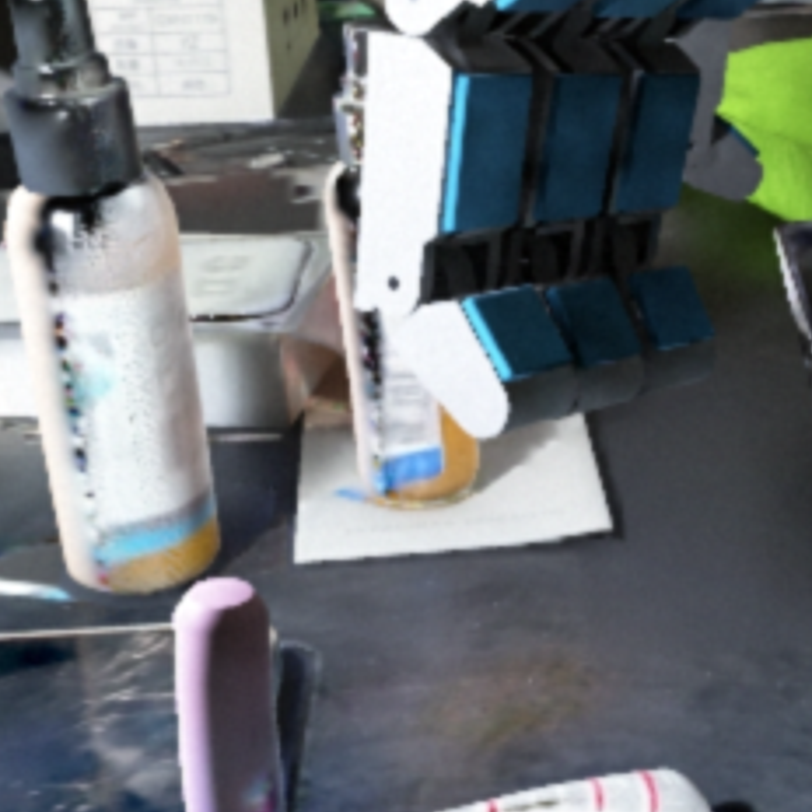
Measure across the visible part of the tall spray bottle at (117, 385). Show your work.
Real span ~ 3.9 cm
Endpoints: (35, 397), (199, 374)
Span in pixels = sqrt((199 - 35)**2 + (397 - 374)**2) = 166 px
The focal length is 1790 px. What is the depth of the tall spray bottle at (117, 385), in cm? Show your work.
Depth = focal length * real span / span in pixels = 1790 * 3.9 / 166 = 42.1 cm
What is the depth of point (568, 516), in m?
0.473
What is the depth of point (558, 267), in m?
0.402
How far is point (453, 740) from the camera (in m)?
0.392
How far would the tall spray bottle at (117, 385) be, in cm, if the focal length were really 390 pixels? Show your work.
Depth = focal length * real span / span in pixels = 390 * 3.9 / 166 = 9.2 cm
